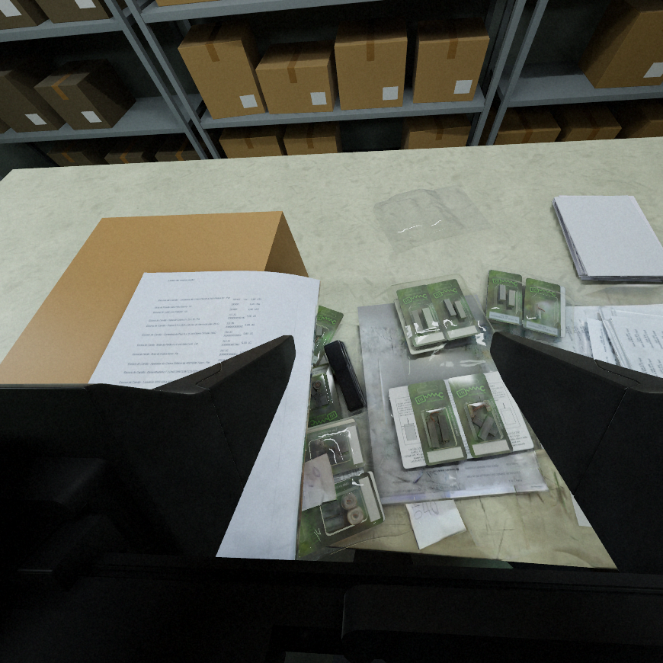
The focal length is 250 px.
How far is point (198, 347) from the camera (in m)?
0.248
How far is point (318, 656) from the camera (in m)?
0.941
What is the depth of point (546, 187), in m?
0.552
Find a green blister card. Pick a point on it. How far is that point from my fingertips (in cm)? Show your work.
Where the fingertips would meet: pixel (392, 345), depth ≈ 10.9 cm
Green blister card: pixel (444, 450), depth ≈ 32.2 cm
Forward = object depth - fingertip depth = 32.2 - 10.9 = 21.3 cm
Right of the fingertips ≈ 9.9 cm
Down from the fingertips ≈ 15.4 cm
Total distance = √(forward² + right² + down²) = √(21.3² + 9.9² + 15.4²) = 28.1 cm
